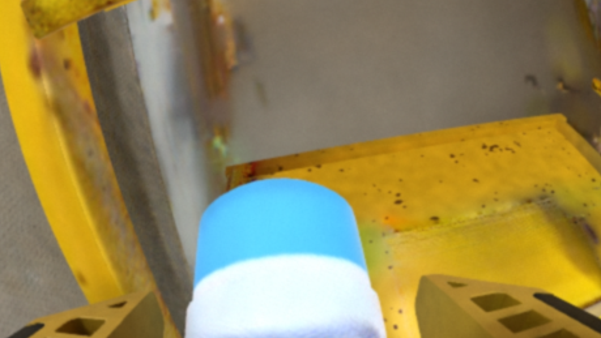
The point at (514, 132) is positioned to the gripper's right.
The Euclidean distance from the gripper fingertips to the point at (541, 243) is sixteen centimetres.
Laterally, the point at (375, 240) lies away from the gripper tips by five centimetres to the right.
The approach depth from the fingertips to the point at (375, 240) is about eight centimetres.
The point at (514, 132) is at a depth of twenty-three centimetres.
